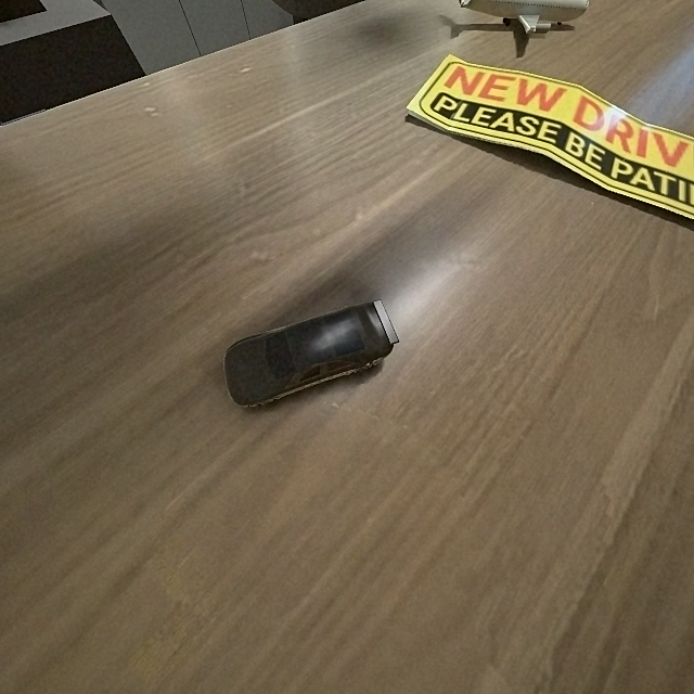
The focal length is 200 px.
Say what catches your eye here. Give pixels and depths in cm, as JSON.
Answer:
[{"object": "black toy car", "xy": [248, 368], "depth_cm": 8.1}]

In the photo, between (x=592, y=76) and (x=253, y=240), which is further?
(x=592, y=76)

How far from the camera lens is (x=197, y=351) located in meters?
0.10

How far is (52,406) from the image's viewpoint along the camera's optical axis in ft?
0.28

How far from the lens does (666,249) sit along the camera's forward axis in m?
0.13

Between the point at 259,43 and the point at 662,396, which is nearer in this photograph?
the point at 662,396

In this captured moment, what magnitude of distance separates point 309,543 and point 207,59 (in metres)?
0.35

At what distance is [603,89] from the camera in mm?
182

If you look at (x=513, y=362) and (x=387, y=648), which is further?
(x=513, y=362)

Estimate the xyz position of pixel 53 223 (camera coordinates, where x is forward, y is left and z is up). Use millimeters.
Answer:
(114, 166, 70)

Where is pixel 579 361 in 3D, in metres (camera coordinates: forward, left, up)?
(0.102, -0.118, -0.007)

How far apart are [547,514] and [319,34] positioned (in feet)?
1.30

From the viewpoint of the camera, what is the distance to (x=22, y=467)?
3.11 inches

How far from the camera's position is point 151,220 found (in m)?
0.12

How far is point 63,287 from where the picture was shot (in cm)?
10.2

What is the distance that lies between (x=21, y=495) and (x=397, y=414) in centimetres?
14.9

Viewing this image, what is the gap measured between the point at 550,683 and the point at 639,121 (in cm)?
35.2

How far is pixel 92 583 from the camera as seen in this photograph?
70 mm
